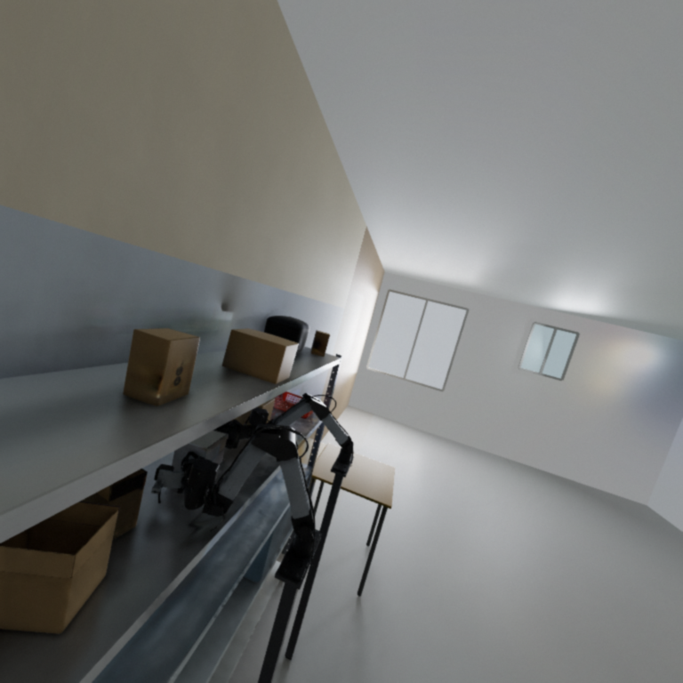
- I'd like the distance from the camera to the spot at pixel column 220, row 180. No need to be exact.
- 100 centimeters
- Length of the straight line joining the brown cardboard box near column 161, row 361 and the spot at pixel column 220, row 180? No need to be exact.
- 72 centimeters
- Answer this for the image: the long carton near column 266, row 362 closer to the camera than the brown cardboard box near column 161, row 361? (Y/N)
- N
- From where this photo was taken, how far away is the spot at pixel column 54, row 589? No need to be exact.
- 52 centimeters
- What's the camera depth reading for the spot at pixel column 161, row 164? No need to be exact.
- 78 centimeters
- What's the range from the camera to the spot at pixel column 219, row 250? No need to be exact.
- 109 centimeters
